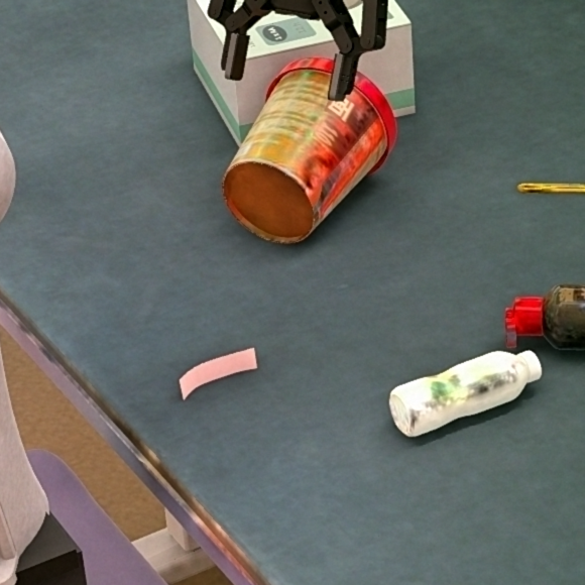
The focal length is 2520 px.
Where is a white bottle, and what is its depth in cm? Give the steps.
Position in the image: (485, 382)
Opposite edges: (392, 416), (528, 367)
Apparent size = √((528 - 392)² + (416 - 367)²) = 145 px
Actual size ≈ 10.8 cm
Depth = focal length · actual size / apparent size = 2520 · 10.8 / 145 = 187.7 cm
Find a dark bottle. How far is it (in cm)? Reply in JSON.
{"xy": [561, 330], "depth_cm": 188.9}
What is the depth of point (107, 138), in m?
2.265
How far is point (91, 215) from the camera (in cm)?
216.0
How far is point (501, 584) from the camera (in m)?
1.707
